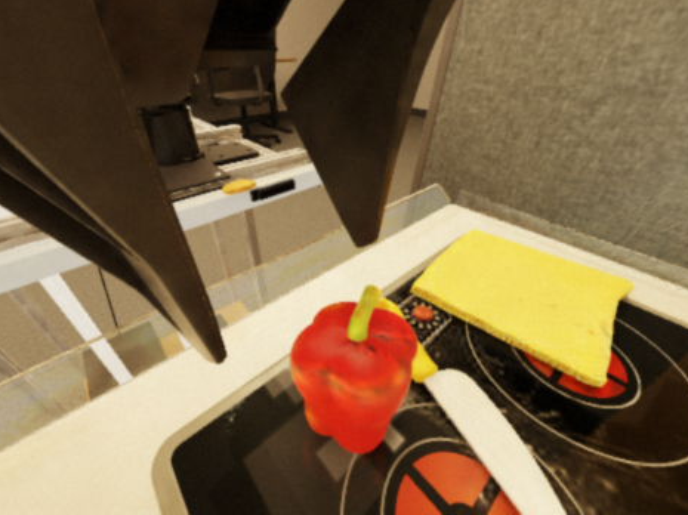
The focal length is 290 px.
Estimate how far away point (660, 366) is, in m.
0.155
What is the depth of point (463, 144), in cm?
43.4
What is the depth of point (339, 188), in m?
0.124
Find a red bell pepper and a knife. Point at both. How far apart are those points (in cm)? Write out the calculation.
Red bell pepper: pixel (355, 391), depth ≈ 9.2 cm
Knife: pixel (514, 481), depth ≈ 11.1 cm
Gap in the image plane ≈ 7.7 cm
Depth gap = 11.1 - 9.2 = 1.9 cm
Total distance = √(gap in the image plane² + depth gap²) = √(7.7² + 1.9²) = 7.9 cm
